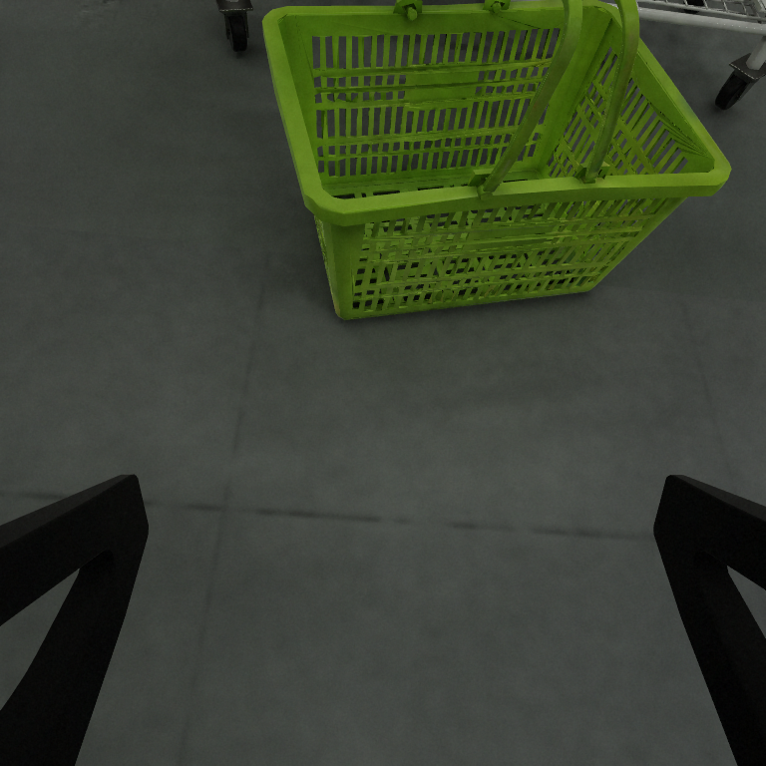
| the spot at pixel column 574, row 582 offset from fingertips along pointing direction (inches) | 10.6 |
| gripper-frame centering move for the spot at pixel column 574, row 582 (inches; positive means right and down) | (6.0, 11.6) |
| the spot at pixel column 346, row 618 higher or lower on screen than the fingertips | lower |
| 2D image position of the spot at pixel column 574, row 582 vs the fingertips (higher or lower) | lower |
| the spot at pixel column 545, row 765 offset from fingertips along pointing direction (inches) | 6.3 |
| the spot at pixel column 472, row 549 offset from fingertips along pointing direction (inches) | 11.2 |
